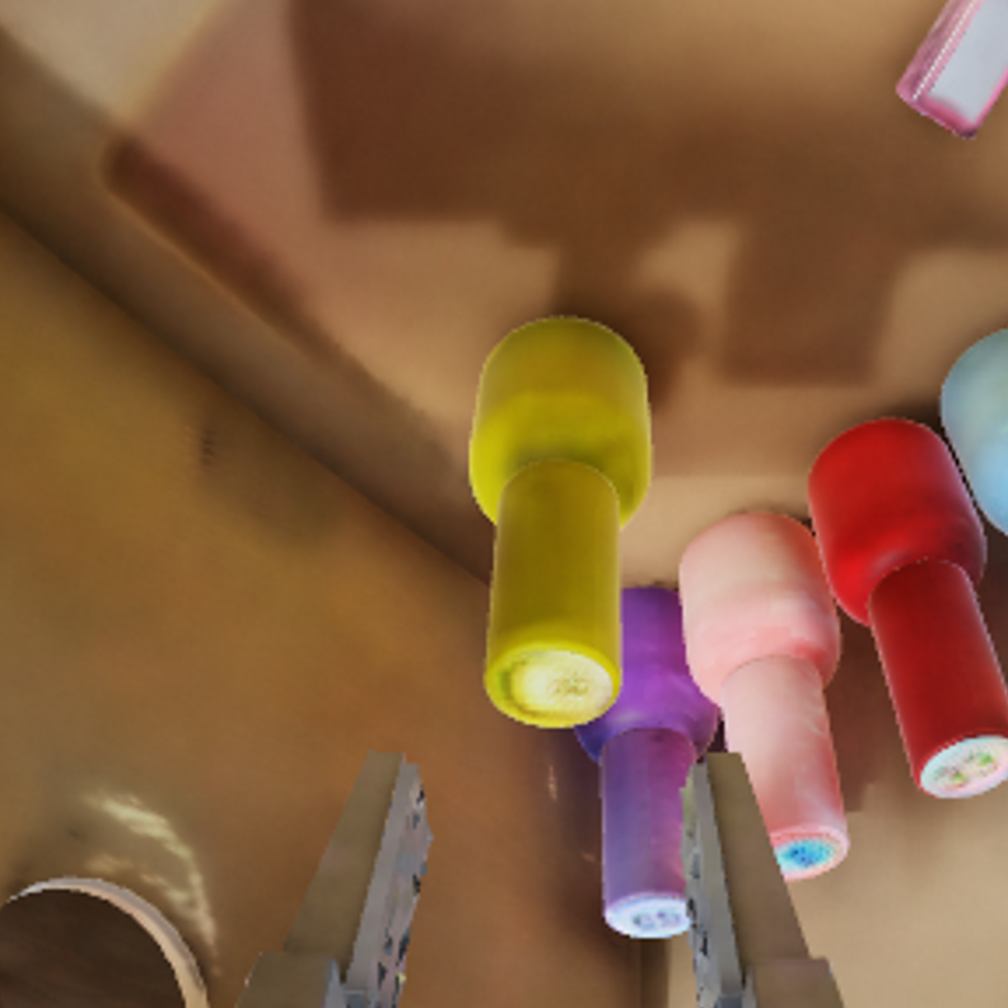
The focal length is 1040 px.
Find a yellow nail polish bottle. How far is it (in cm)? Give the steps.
Location: (575, 407)
Opposite edges: (473, 423), (650, 423)
Size in the image = 650 - 473 = 177 px
Real size ~ 3.0 cm
Distance = focal length * real size / size in the image = 1040 * 3.0 / 177 = 17.6 cm
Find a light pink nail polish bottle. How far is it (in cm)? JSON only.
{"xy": [750, 589], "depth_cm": 19.6}
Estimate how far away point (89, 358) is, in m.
0.17
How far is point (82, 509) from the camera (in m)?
0.15
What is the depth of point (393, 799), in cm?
11.3
